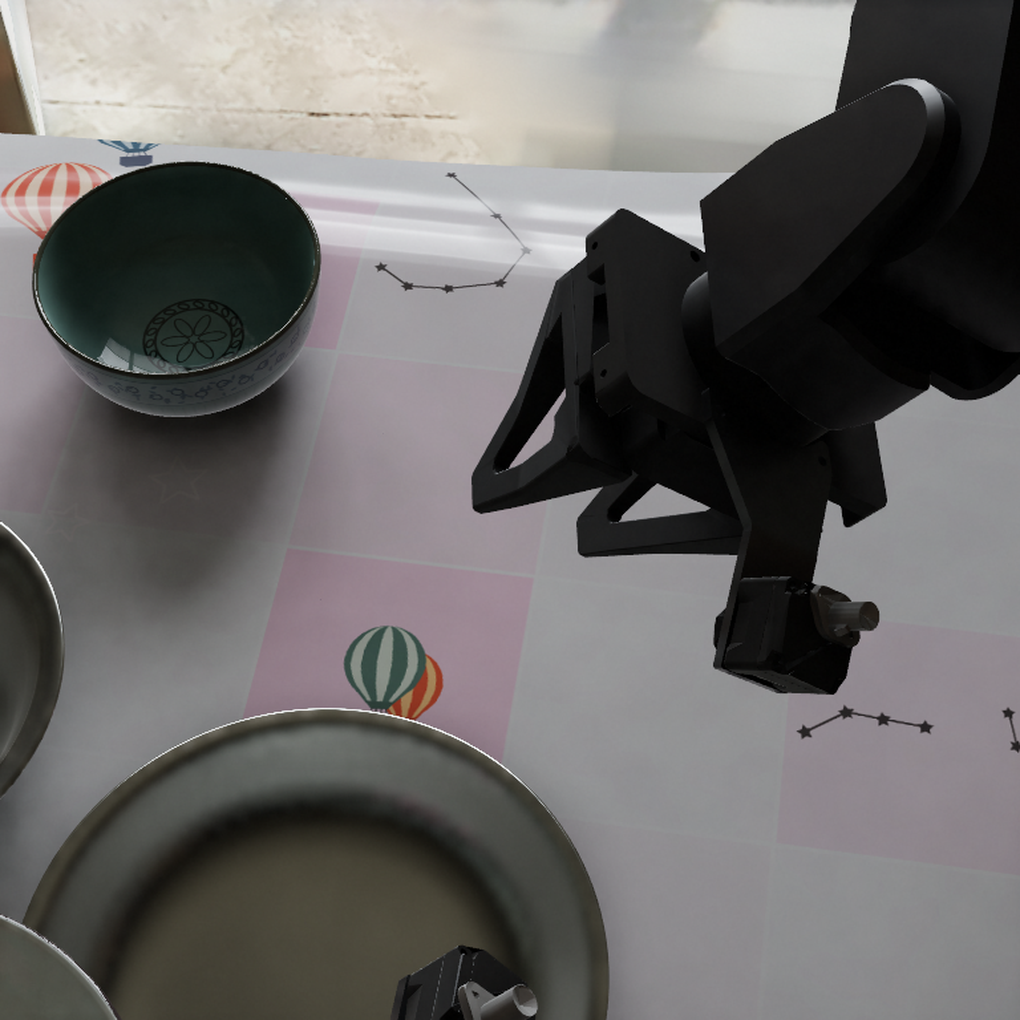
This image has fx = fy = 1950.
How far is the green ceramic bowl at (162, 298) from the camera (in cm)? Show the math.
Real size: about 11.1 cm
Edges: (31, 288), (320, 288)
Size in pixels = 320 - 31 = 289 px
Distance = focal length * real size / size in pixels = 1950 * 11.1 / 289 = 74.9 cm
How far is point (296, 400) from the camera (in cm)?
78.1
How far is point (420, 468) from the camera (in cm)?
76.1
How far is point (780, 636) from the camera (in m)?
0.492
